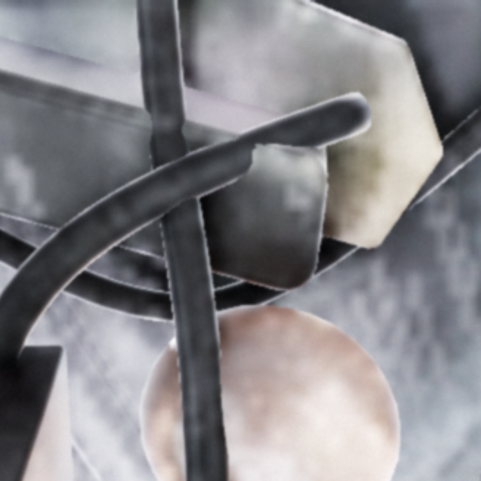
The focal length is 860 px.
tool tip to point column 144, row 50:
0.05 metres
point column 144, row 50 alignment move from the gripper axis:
left 0.02 metres, then up 0.04 metres
